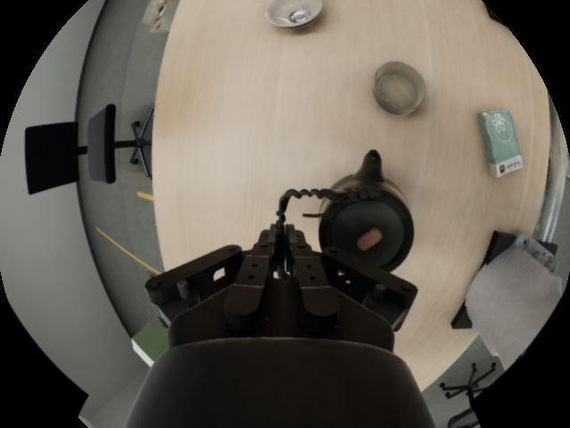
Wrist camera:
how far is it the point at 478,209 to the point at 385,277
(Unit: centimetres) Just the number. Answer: 22.5
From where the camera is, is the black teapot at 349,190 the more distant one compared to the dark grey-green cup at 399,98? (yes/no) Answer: No
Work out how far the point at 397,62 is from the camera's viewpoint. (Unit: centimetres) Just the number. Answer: 14.0
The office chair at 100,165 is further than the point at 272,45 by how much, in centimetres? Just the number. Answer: 60.0
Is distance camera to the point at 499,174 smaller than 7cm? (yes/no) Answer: No
